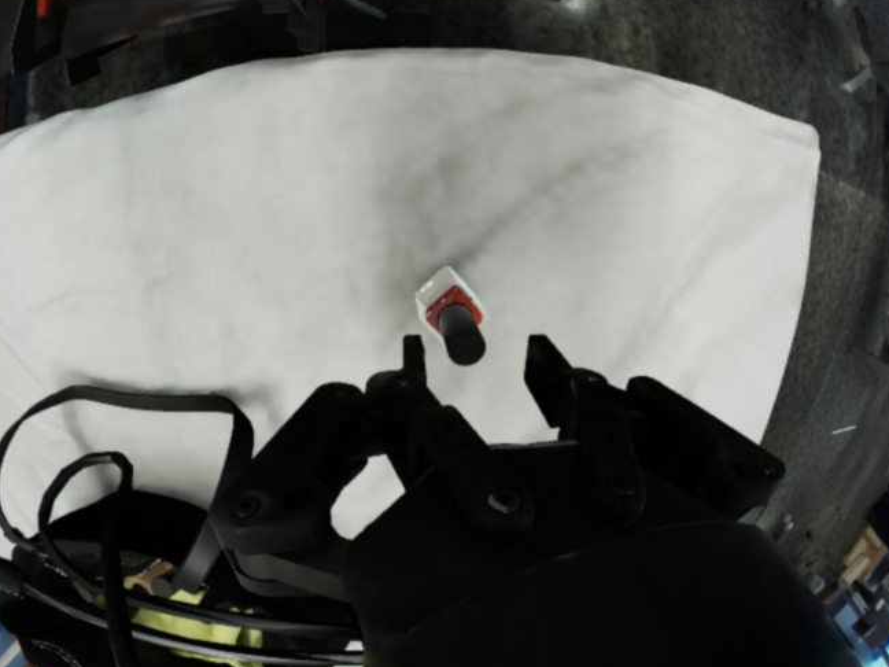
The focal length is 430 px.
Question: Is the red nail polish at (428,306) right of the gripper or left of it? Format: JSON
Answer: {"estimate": "left"}

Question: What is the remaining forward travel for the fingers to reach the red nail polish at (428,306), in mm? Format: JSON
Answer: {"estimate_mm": 46}

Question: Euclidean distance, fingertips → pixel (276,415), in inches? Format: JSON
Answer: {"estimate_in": 6.6}

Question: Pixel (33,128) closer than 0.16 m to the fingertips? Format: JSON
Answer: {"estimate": false}

